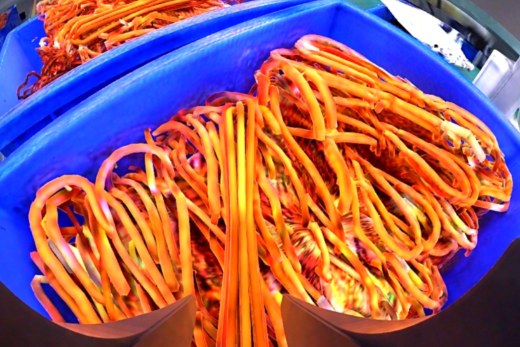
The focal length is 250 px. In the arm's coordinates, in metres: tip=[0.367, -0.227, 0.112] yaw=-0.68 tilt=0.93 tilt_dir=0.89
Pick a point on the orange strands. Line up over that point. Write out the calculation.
Orange strands: pixel (312, 49)
Where the gripper would land: (237, 301)
Error right in the image ≈ 0.071 m
Error up in the image ≈ 0.203 m
Image right, in the arm's axes = (cos(yaw), sin(yaw)) = (cos(-0.68), sin(-0.68)) = (0.778, -0.629)
Image up, in the arm's axes = (-sin(yaw), cos(yaw)) = (0.629, 0.778)
Move = error right × image right + error up × image up = 0.071 × (0.778, -0.629) + 0.203 × (0.629, 0.778) = (0.183, 0.113) m
Goal = tip + move = (0.367, -0.227) + (0.183, 0.113) = (0.550, -0.114) m
Distance to move = √(0.183² + 0.113²) = 0.215 m
Already lined up (within 0.02 m)? 0.215 ≥ 0.02, so no
